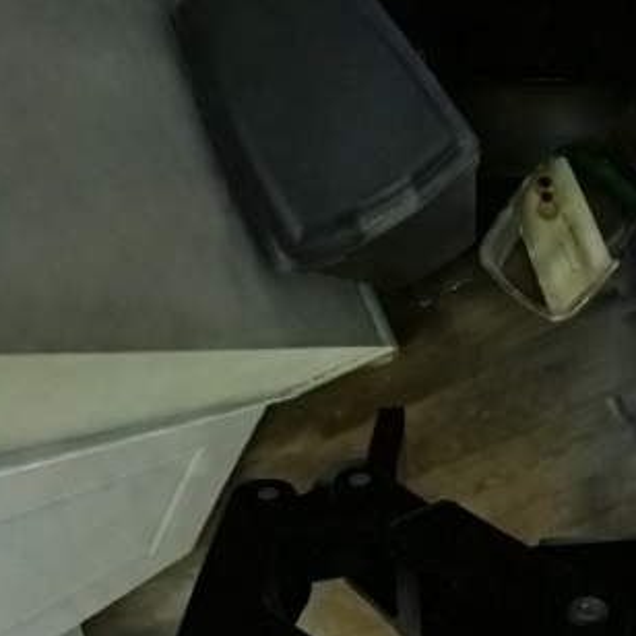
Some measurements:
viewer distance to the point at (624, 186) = 75.5 cm.
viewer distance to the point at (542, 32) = 90.4 cm.
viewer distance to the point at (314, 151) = 54.6 cm.
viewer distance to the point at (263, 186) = 56.2 cm.
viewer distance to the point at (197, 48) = 60.4 cm.
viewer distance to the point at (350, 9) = 54.5 cm.
